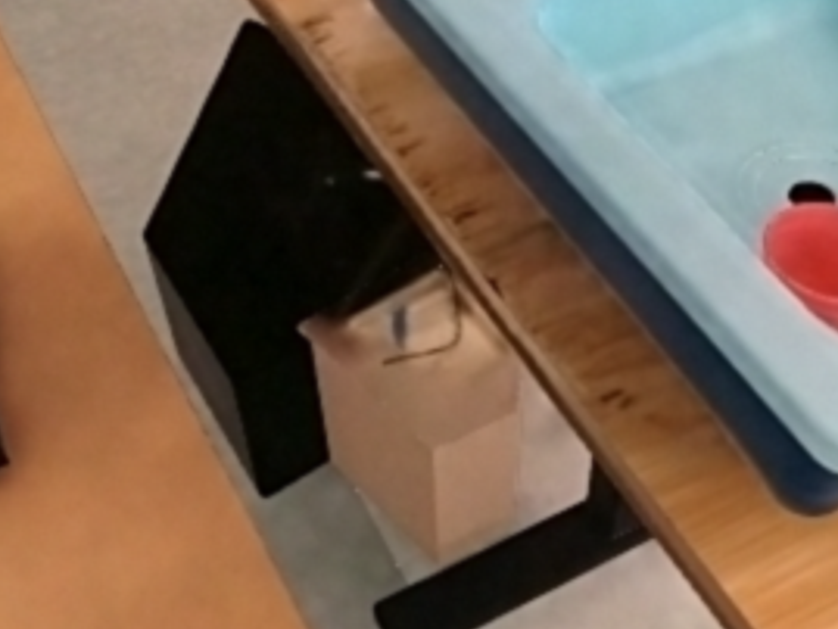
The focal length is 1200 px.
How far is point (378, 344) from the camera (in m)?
1.084
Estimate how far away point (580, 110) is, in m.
0.424
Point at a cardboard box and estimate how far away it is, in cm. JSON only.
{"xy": [378, 347], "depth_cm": 108.2}
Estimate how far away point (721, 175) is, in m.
0.477
